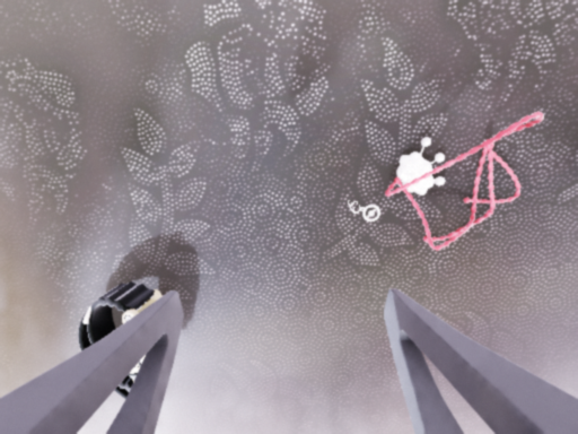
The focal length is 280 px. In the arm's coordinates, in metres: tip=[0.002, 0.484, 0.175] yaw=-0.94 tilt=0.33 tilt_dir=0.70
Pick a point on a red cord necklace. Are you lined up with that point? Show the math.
Red cord necklace: at (412, 163)
Where the gripper would land: (287, 239)
Error right in the image ≈ 0.083 m
Error up in the image ≈ 0.053 m
Image right, in the arm's axes = (cos(yaw), sin(yaw)) = (cos(-0.94), sin(-0.94)) = (0.590, -0.808)
Image up, in the arm's axes = (-sin(yaw), cos(yaw)) = (0.808, 0.590)
Move = error right * image right + error up * image up = 0.083 * (0.590, -0.808) + 0.053 * (0.808, 0.590) = (0.092, -0.036) m
Goal = tip + move = (0.002, 0.484) + (0.092, -0.036) = (0.094, 0.448) m
Length of the move = sqrt(0.092^2 + (-0.036)^2) = 0.099 m
Lined up (within 0.02 m)? 0.099 >= 0.02, so no
